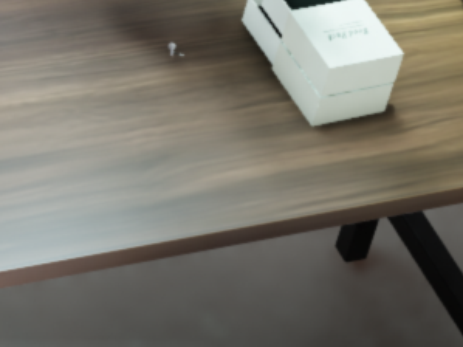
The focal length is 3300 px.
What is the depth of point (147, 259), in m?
2.808
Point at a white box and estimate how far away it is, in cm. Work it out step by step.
Pixel: (341, 61)
Endpoints: (293, 57), (368, 5)
Size in the image = sqrt((368 - 293)^2 + (57 - 5)^2) = 91 px
Physical size ≈ 8.6 cm
Depth = focal length * physical size / size in the image = 3300 * 8.6 / 91 = 311.9 cm
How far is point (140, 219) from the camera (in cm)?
281.7
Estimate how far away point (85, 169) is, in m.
2.852
